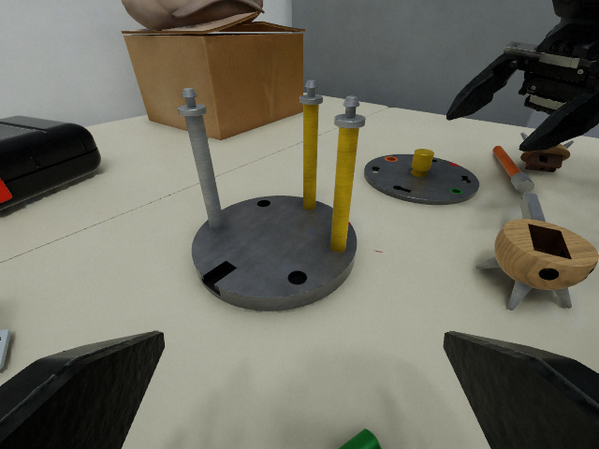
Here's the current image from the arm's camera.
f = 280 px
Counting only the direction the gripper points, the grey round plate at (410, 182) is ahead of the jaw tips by 0.26 m.
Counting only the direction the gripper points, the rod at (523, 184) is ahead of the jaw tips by 0.24 m.
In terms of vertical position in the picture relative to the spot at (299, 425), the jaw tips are further up.
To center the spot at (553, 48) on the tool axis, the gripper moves 0.20 m right and 0.14 m up.
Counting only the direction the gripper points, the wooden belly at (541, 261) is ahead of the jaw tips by 0.09 m.
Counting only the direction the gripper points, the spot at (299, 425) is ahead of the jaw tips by 0.04 m.
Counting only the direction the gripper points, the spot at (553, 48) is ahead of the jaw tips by 0.17 m.
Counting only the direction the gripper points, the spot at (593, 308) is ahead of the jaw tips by 0.10 m.
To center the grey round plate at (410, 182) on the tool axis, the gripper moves 0.13 m right and 0.03 m up.
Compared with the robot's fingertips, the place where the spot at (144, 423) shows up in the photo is lower.
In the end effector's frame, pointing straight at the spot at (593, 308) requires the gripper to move down.
